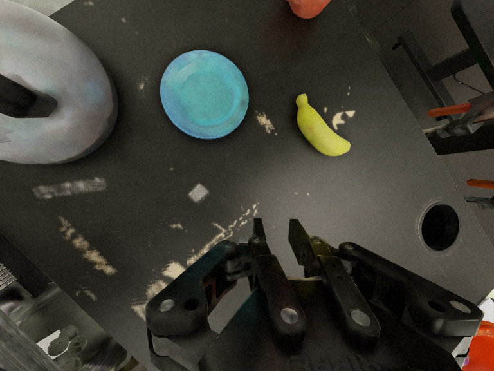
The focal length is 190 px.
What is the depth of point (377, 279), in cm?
10.0
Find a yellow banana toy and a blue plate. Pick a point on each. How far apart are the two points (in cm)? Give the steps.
Yellow banana toy: at (308, 120), depth ≈ 22.4 cm
Blue plate: at (217, 87), depth ≈ 22.0 cm
Gap across the image ≈ 11.5 cm
Depth gap = 22.4 − 22.0 = 0.4 cm
Distance = √(gap across the image² + depth gap²) = √(11.5² + 0.4²) = 11.5 cm
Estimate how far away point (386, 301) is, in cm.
10.1
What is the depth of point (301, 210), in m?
0.25
